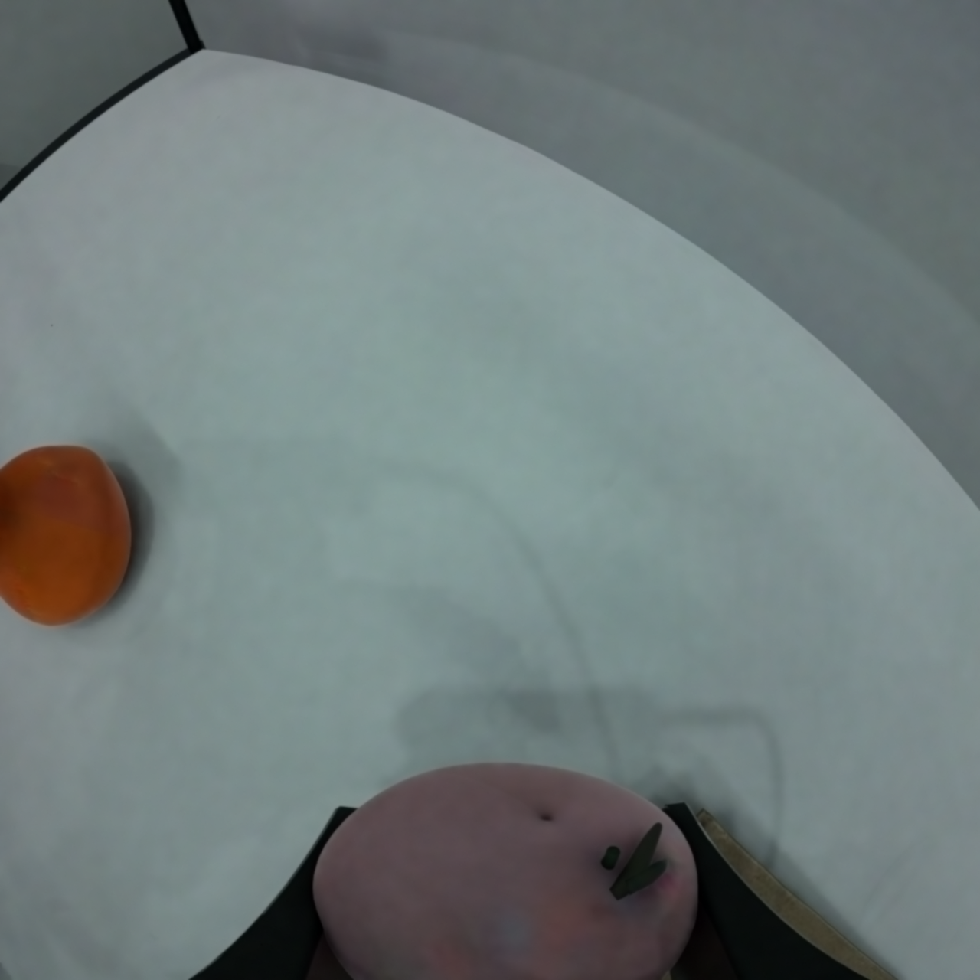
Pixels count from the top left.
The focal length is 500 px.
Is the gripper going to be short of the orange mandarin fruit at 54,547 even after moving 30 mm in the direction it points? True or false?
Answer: true
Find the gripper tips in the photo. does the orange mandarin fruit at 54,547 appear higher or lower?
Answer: higher
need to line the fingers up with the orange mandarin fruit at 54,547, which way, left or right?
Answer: left
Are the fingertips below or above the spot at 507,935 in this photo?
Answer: above
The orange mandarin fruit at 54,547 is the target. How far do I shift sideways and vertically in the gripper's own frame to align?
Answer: 172 mm left / 37 mm up
